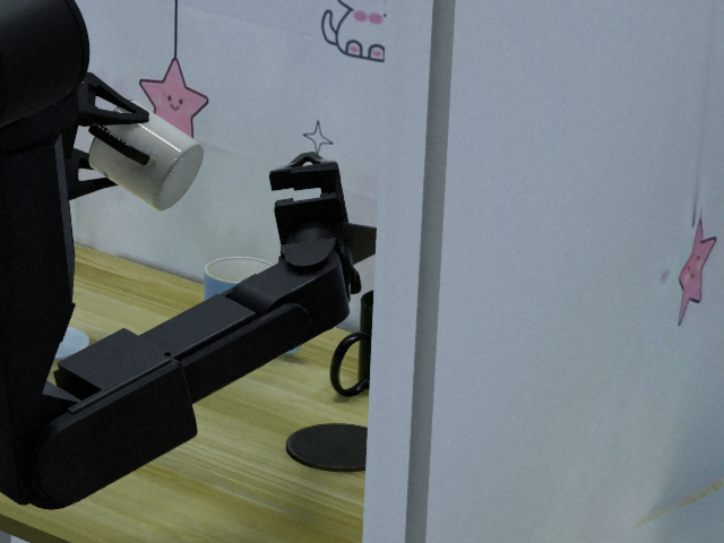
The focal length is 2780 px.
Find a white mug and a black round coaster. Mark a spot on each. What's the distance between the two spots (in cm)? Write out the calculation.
White mug: pixel (163, 178), depth ≈ 291.8 cm
Black round coaster: pixel (334, 439), depth ≈ 283.3 cm
Difference across the image ≈ 32.4 cm
Depth difference = 291.8 - 283.3 = 8.5 cm
Straight-line distance = √(difference across the image² + depth difference²) = √(32.4² + 8.5²) = 33.5 cm
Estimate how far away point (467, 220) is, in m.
2.38
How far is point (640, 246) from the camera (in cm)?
262.0
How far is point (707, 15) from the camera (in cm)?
259.8
